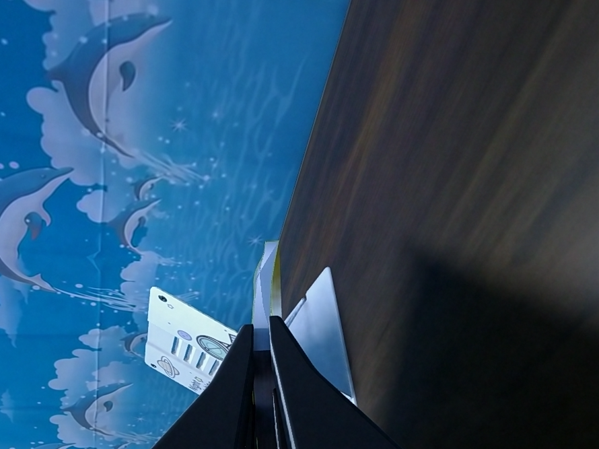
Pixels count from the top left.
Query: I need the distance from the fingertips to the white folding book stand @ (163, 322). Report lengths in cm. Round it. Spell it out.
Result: twenty-eight centimetres
